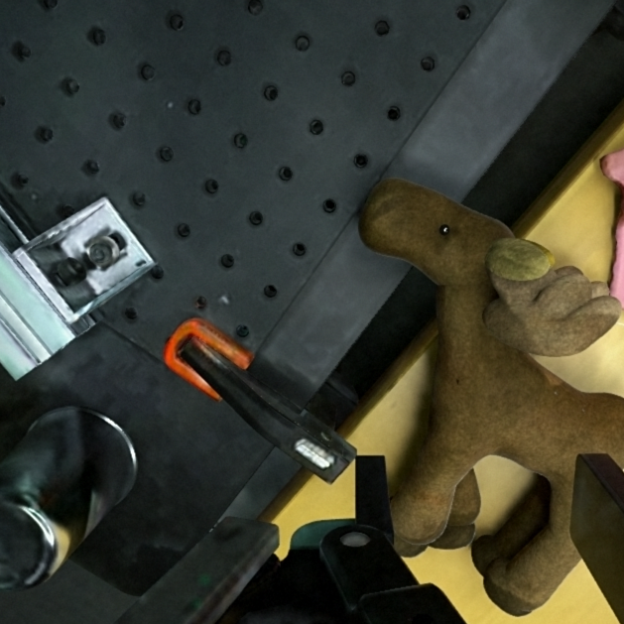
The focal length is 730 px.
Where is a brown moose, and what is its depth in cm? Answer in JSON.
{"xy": [515, 293], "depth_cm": 30.8}
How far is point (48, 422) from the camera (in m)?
0.39
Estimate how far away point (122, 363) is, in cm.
39.1
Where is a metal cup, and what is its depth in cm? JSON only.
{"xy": [46, 495], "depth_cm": 32.7}
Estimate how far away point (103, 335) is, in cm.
38.6
